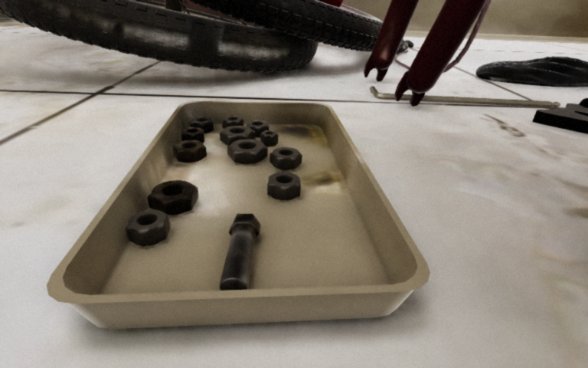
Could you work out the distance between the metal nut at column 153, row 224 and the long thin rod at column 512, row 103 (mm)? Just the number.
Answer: 325
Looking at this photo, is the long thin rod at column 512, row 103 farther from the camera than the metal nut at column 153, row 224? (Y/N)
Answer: Y
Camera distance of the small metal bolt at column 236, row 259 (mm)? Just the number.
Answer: 102
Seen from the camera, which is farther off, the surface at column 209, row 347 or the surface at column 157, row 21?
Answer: surface at column 157, row 21
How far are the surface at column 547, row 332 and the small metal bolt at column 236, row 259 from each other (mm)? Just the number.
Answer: 92
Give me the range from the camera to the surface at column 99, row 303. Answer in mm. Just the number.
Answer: 80
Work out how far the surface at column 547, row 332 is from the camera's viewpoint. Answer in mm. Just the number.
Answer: 96
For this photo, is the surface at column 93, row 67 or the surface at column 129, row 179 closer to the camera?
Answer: surface at column 129, row 179
